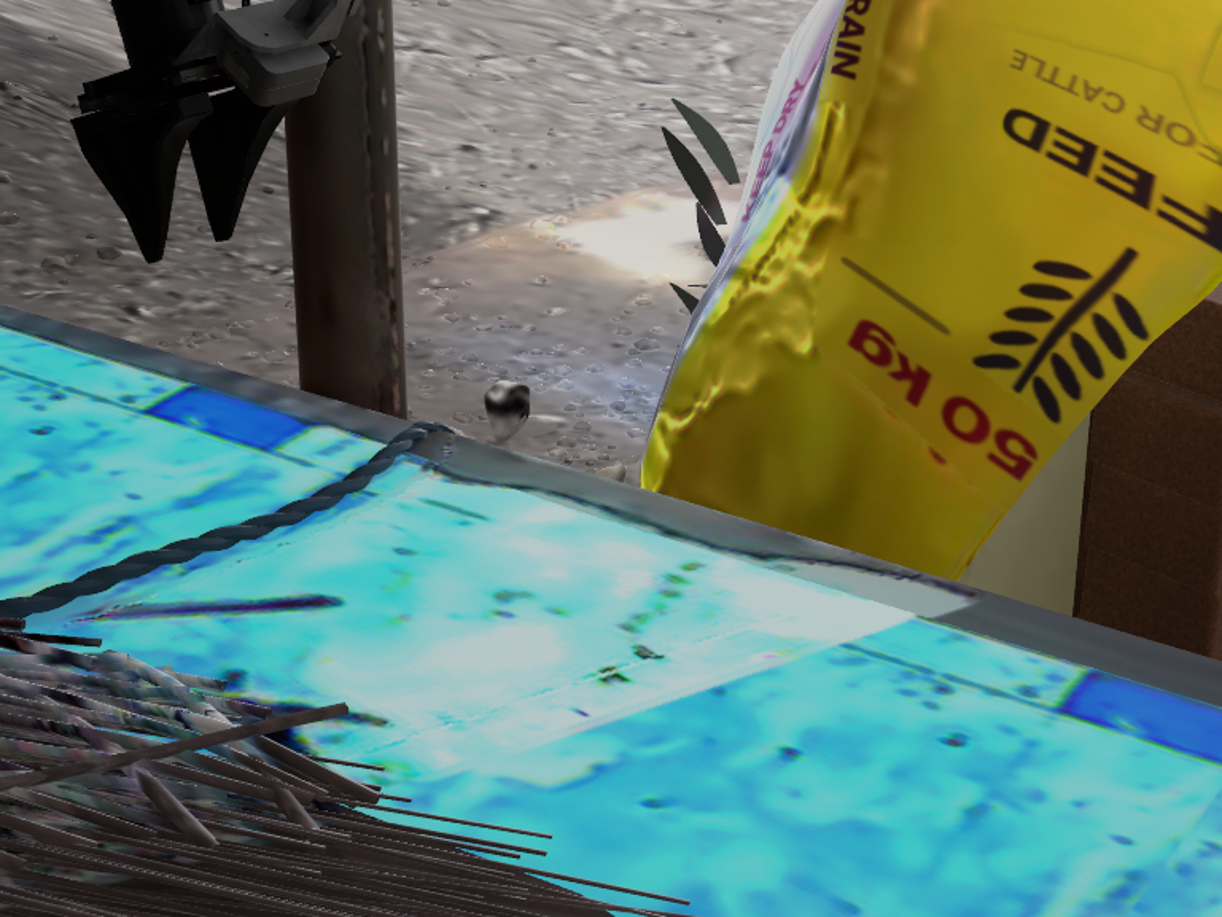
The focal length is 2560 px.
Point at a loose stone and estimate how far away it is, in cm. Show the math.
Position in the image: (502, 411)
Endpoints: (506, 380), (506, 438)
Span in pixels = 438 - 380 = 58 px
Physical span ≈ 5.3 cm
Depth = focal length × physical span / span in pixels = 2560 × 5.3 / 58 = 233.9 cm
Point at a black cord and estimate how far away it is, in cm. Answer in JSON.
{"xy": [260, 526], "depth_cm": 71.2}
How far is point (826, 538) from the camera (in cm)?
163.2
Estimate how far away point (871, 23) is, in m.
1.52
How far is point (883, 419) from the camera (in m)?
1.59
